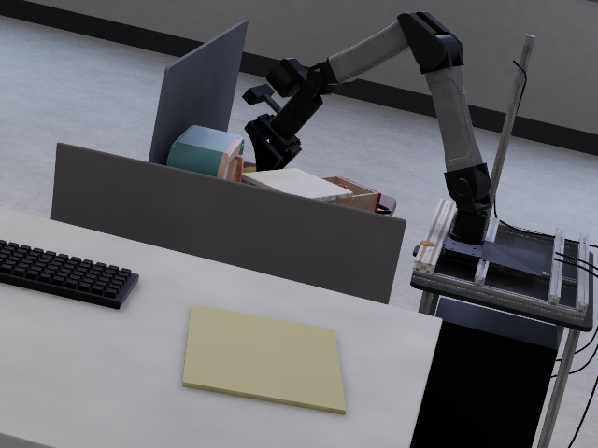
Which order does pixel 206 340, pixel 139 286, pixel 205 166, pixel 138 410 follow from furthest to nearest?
pixel 205 166, pixel 139 286, pixel 206 340, pixel 138 410

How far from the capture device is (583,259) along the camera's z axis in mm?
3007

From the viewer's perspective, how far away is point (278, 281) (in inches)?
91.63

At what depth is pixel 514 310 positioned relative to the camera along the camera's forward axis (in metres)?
2.718

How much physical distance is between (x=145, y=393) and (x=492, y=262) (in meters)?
1.155

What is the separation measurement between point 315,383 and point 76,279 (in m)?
0.389

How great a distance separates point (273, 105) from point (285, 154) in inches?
4.53

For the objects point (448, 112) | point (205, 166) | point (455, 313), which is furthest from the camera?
point (455, 313)

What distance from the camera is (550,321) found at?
2711mm

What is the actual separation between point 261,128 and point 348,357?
1.061m

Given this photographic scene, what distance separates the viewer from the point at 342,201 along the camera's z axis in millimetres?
2765

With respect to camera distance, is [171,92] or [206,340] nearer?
[206,340]

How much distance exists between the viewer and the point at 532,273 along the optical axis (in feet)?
9.246

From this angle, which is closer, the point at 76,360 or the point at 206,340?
the point at 76,360

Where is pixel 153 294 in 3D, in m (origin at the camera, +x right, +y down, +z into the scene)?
(-0.210, 0.102, 2.162)

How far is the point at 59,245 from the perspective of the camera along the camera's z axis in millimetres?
2277

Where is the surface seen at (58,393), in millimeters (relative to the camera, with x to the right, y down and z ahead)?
(-287, 203, 1781)

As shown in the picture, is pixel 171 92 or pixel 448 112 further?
pixel 448 112

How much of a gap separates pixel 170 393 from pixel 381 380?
1.068 feet

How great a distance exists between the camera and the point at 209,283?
2255 millimetres

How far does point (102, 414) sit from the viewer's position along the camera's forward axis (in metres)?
1.749

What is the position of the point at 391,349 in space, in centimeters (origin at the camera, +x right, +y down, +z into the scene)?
(13.3, 18.0, 214.5)

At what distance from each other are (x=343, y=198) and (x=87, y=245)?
611 mm
